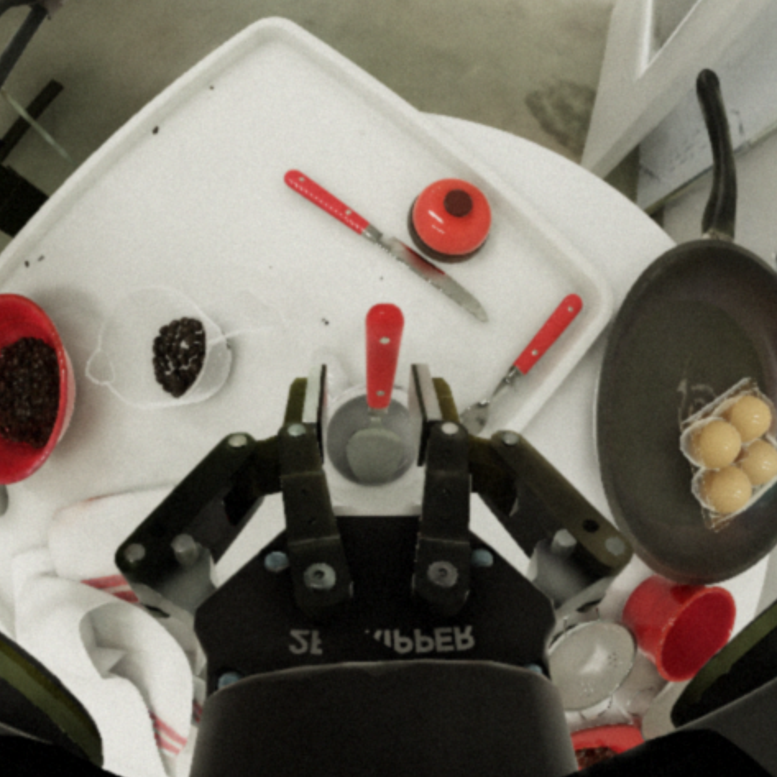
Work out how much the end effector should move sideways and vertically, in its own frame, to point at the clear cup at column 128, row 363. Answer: In the tool frame, pointing the fingers straight at the clear cup at column 128, row 363 calls for a shift of 175 mm to the left and 68 mm down.
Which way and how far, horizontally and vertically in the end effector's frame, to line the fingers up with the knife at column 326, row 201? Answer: Move 29 mm to the left and 23 mm up.
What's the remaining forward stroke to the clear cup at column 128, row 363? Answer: 117 mm in the pointing direction.
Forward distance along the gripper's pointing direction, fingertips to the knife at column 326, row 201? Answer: Something like 228 mm.
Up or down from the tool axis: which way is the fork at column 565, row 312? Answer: To aim directly at the fork at column 565, row 312, the end effector must shift, in its own frame, down.
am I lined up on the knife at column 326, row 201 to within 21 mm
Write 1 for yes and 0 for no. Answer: 0
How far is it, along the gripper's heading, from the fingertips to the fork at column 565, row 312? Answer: 171 mm ahead.
